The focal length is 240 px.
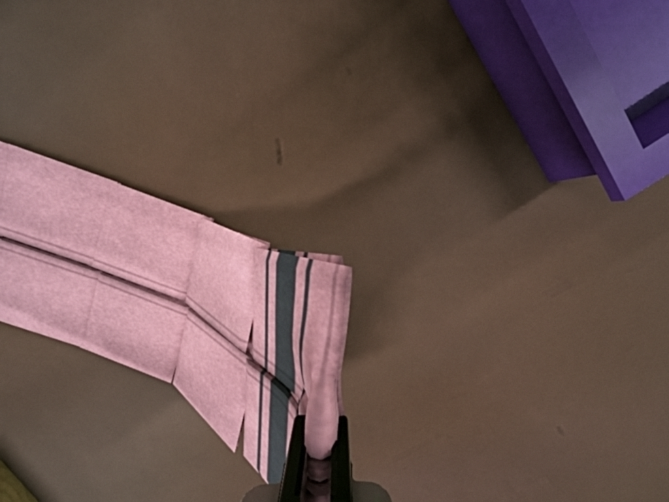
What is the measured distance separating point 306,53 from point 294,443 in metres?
0.255

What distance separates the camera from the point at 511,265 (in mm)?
218

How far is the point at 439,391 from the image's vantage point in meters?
0.235

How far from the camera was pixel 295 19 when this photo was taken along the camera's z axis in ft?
0.630

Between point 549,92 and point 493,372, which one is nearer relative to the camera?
point 549,92

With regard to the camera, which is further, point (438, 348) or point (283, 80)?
point (438, 348)

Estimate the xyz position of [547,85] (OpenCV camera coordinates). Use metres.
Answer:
(0.144, -0.112, 0.162)

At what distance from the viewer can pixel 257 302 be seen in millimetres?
158

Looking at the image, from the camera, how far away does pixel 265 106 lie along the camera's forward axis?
0.660ft

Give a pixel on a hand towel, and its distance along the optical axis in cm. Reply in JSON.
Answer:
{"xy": [214, 283], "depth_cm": 18.8}

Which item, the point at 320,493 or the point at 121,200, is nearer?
the point at 320,493

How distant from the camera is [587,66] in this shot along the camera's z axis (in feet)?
0.457

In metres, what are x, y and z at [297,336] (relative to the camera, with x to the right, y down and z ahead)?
(-0.019, 0.044, 0.125)

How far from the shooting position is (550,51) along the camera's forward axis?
0.454ft

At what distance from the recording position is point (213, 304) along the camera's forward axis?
188 mm

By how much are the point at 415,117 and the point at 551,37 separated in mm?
86

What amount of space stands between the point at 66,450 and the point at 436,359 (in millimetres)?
386

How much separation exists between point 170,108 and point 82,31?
8.8 centimetres
